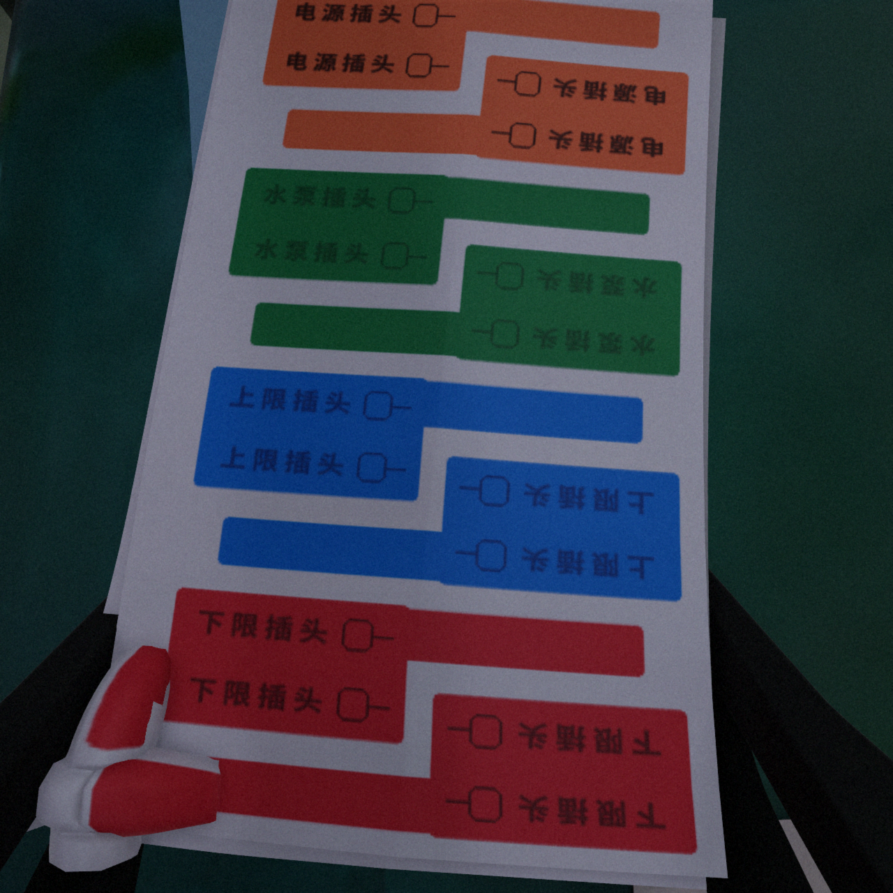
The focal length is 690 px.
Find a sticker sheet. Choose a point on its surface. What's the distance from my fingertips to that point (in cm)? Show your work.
Where the fingertips would meet: pixel (423, 578), depth ≈ 11.8 cm
Sticker sheet: pixel (368, 367), depth ≈ 10.3 cm
Forward = object depth - fingertip depth = 10.3 - 11.8 = -1.5 cm
Right of the fingertips ≈ -0.8 cm
Down from the fingertips ≈ -3.4 cm
Distance = sqrt(forward^2 + right^2 + down^2) = sqrt((-1.5)^2 + (-0.8)^2 + (-3.4)^2) = 3.8 cm
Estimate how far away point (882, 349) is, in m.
0.26
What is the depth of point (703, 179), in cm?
11.1
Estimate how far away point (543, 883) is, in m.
0.21
